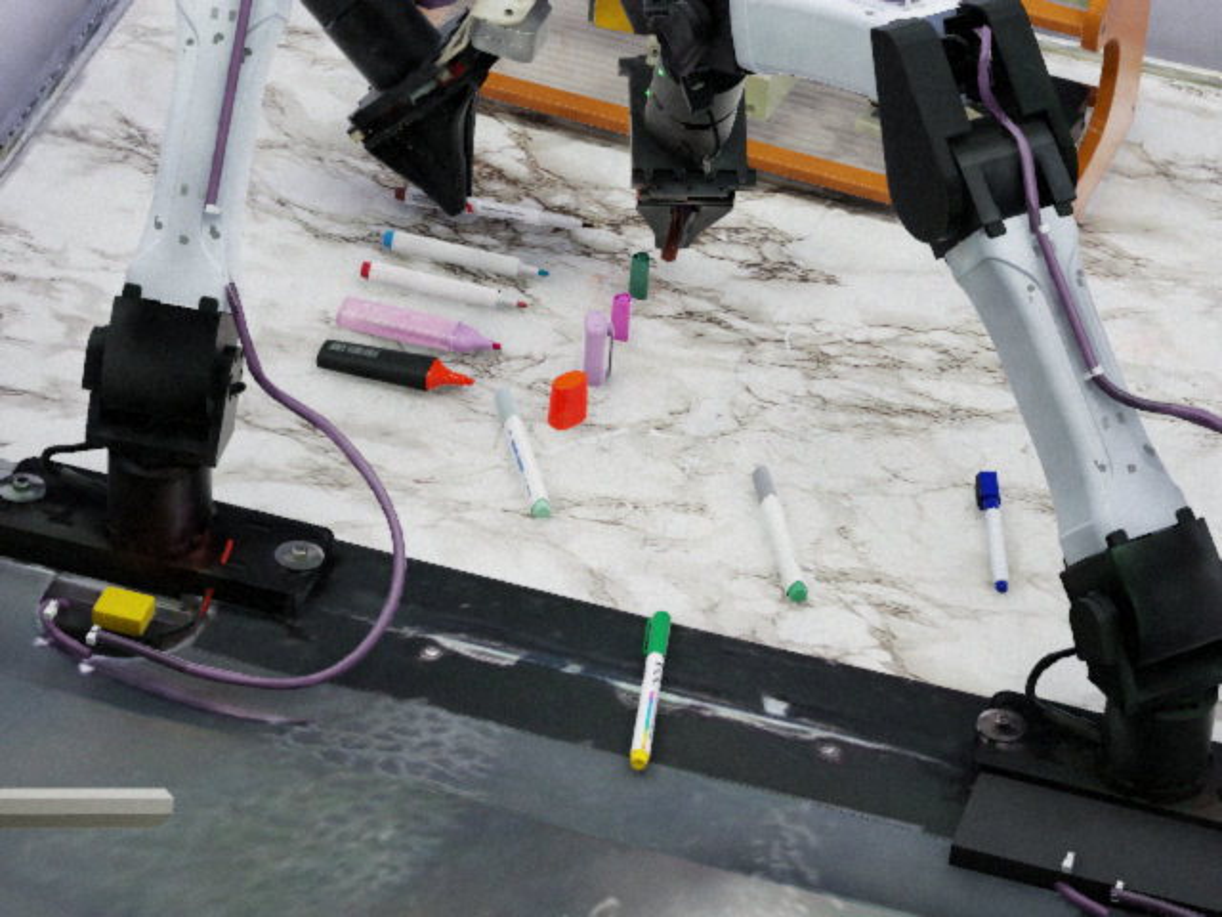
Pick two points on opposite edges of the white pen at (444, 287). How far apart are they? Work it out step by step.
Actual size ≈ 11.2 cm
Endpoints: (361, 269), (526, 305)
Size in the image = √((526 − 361)² + (305 − 269)²) = 169 px
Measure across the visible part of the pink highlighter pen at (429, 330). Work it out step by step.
Actual size ≈ 10.7 cm
Endpoints: (338, 310), (500, 346)
Size in the image = √((500 − 338)² + (346 − 310)²) = 166 px
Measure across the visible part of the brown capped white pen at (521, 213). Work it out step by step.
Actual size ≈ 8.7 cm
Endpoints: (467, 205), (595, 226)
Size in the image = √((595 − 467)² + (226 − 205)²) = 130 px
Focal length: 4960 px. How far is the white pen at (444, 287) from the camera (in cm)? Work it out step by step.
Depth = focal length × actual size ÷ size in the image = 4960 × 11.2 ÷ 169 = 328.7 cm
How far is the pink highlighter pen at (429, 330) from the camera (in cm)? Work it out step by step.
Depth = focal length × actual size ÷ size in the image = 4960 × 10.7 ÷ 166 = 319.7 cm
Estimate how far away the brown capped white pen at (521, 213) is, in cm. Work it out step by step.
Depth = focal length × actual size ÷ size in the image = 4960 × 8.7 ÷ 130 = 331.9 cm
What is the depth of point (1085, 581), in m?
2.791
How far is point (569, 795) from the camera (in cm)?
282.8
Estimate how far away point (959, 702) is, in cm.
291.4
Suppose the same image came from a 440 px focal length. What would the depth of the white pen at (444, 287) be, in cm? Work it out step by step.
Depth = focal length × actual size ÷ size in the image = 440 × 11.2 ÷ 169 = 29.2 cm
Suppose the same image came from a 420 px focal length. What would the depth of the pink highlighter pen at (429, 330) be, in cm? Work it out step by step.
Depth = focal length × actual size ÷ size in the image = 420 × 10.7 ÷ 166 = 27.1 cm
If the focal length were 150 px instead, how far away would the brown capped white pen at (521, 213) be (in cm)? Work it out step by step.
Depth = focal length × actual size ÷ size in the image = 150 × 8.7 ÷ 130 = 10.0 cm
